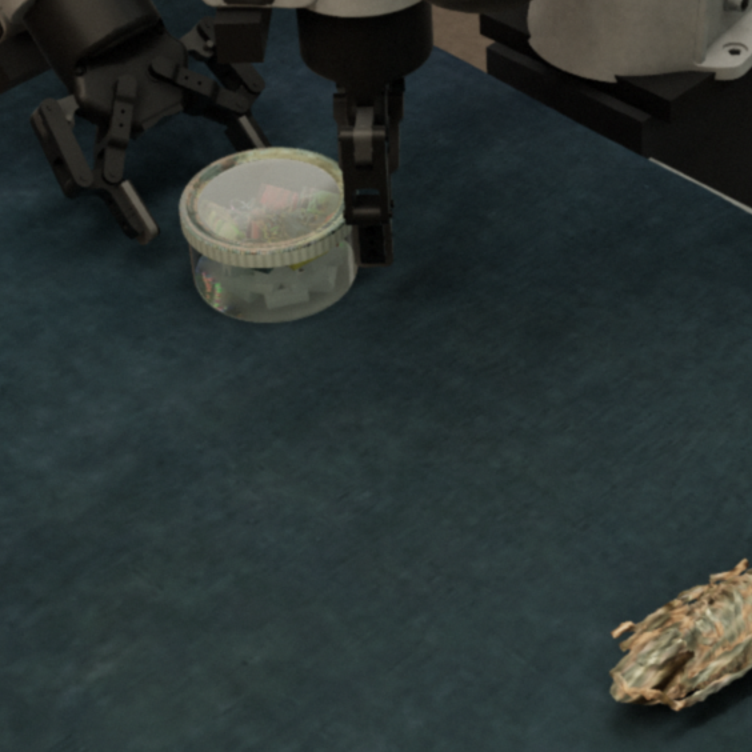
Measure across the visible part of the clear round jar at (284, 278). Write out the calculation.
True size ~ 9.6 cm
Edge pixels: (196, 286), (357, 273)
Size in the image = sqrt((357 - 196)**2 + (286 - 273)**2) = 162 px
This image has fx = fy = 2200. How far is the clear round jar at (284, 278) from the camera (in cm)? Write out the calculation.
Distance from the camera = focal length * true size / size in the image = 2200 * 9.6 / 162 = 130.4 cm
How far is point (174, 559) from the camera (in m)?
1.138
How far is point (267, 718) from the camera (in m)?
1.046
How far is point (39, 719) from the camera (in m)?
1.058
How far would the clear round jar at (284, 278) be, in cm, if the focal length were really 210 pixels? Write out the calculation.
Distance from the camera = focal length * true size / size in the image = 210 * 9.6 / 162 = 12.4 cm
